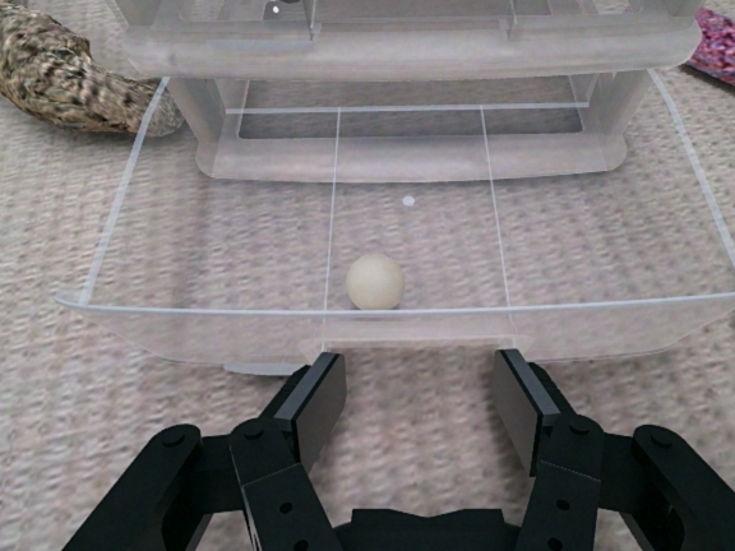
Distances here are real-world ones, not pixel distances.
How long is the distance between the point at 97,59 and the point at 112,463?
0.23 metres

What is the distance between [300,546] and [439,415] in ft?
0.31

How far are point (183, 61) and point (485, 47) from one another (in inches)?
4.29

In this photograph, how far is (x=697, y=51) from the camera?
23.4 centimetres

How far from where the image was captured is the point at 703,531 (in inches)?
3.05

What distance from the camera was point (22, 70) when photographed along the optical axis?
218mm

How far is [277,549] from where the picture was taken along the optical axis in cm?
7.5

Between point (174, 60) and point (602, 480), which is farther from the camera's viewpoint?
point (174, 60)

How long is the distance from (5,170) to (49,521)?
174mm

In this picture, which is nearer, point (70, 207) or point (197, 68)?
point (197, 68)

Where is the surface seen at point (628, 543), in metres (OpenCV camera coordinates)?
(0.089, 0.091, 0.137)

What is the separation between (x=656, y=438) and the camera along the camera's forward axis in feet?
0.32

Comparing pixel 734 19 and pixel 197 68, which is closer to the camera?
pixel 197 68

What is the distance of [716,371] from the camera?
0.16 meters

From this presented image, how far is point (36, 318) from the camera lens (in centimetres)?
19.6

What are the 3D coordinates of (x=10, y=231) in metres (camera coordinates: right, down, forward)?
(-0.165, -0.021, 0.218)

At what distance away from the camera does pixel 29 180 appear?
0.23 meters

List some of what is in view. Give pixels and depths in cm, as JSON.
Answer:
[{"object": "round ball", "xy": [383, 281], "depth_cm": 15.4}]
